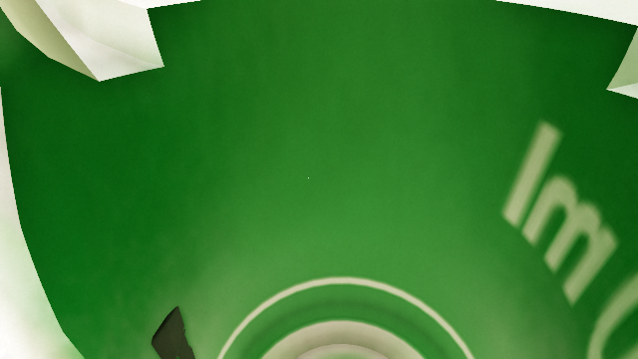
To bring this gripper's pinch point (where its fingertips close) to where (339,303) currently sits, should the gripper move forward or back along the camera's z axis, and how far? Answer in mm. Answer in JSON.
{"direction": "forward", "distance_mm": 35}

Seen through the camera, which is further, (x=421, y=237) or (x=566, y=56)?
(x=421, y=237)

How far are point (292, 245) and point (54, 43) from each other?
0.302 feet

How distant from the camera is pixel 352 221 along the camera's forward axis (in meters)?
0.102

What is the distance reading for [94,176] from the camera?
2.00 inches

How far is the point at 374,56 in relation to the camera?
2.85 inches

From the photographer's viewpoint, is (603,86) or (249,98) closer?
(603,86)

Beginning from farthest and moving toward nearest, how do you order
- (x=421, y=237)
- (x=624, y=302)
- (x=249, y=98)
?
(x=421, y=237) > (x=249, y=98) > (x=624, y=302)

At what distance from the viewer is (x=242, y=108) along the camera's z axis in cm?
7.3

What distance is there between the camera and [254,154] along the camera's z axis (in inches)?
3.18

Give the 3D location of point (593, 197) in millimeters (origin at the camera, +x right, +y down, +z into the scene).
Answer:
(38, 3, 57)

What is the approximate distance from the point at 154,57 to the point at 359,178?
0.254ft

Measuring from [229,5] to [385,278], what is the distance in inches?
3.24

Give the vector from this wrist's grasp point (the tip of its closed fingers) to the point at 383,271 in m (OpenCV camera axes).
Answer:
(0.011, -0.002, 0.021)

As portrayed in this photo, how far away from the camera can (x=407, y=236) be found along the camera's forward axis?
100 mm

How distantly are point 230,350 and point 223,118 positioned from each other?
0.221 feet

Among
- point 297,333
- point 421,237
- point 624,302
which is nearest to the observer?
point 624,302

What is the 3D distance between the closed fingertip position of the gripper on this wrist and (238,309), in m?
0.030

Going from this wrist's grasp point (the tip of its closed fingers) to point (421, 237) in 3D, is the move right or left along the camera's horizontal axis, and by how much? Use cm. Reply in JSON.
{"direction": "right", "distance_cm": 1.8}

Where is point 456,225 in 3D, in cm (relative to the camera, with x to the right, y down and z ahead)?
(2.9, 1.0, 8.8)

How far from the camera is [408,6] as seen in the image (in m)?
0.066

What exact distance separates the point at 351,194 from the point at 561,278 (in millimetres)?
45

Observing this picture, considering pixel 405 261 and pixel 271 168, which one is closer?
pixel 271 168

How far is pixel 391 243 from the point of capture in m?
0.105

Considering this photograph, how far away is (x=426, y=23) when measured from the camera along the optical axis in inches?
2.62

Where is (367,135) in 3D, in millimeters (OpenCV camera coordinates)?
(10, -9, 84)

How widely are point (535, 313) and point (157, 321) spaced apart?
66 millimetres
